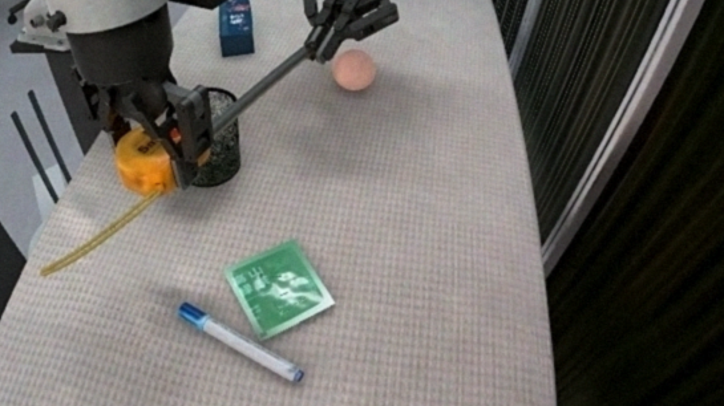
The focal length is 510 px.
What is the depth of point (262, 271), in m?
0.530
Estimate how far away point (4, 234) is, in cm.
63.1
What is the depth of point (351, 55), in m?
0.675
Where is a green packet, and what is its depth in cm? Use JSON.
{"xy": [262, 281], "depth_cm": 52.2}
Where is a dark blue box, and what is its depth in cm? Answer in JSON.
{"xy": [239, 24], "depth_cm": 74.9}
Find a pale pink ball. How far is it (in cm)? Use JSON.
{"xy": [352, 74], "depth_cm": 67.8}
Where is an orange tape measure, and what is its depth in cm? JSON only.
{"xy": [146, 177], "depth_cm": 38.7}
